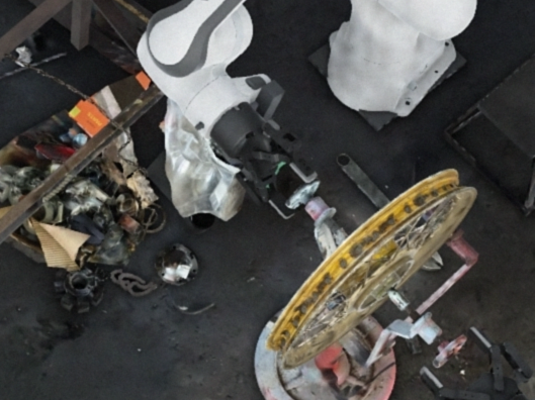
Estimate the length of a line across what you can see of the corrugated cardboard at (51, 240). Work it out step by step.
True size ≈ 5.9 cm
Endpoints: (45, 261), (56, 226)
Size in pixels = sqrt((56 - 45)^2 + (261 - 226)^2) = 37 px
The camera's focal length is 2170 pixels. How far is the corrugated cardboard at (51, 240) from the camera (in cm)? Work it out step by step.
Depth = focal length * true size / size in pixels = 2170 * 5.9 / 37 = 346.0 cm
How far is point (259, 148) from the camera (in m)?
3.126
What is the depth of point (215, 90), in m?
3.143
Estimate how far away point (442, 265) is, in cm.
342.2
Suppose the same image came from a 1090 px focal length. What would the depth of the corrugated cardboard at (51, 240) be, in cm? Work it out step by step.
Depth = focal length * true size / size in pixels = 1090 * 5.9 / 37 = 173.8 cm
